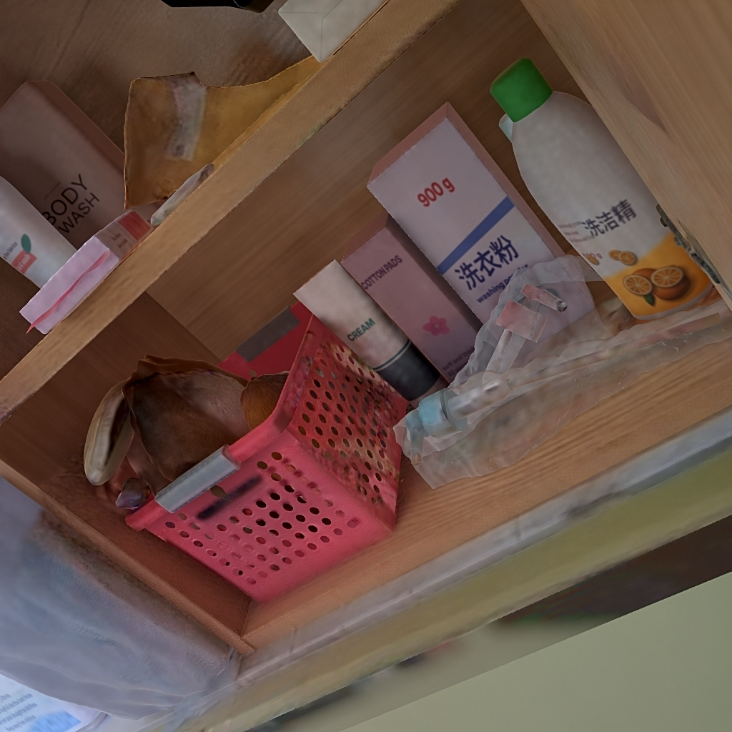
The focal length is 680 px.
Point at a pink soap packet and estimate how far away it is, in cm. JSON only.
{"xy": [74, 288], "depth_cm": 40.2}
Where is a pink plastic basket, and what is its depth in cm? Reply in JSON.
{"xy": [277, 344], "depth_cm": 69.1}
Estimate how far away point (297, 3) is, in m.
0.380
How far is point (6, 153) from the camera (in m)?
0.575
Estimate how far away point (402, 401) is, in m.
0.670
